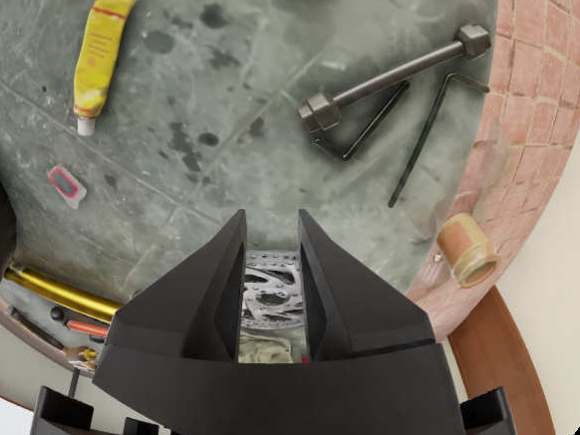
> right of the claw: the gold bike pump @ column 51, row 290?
No
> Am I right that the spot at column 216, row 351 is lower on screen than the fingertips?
Yes
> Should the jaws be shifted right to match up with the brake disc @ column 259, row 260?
No
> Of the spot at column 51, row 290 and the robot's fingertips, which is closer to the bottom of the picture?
The spot at column 51, row 290
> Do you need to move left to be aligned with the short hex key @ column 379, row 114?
No
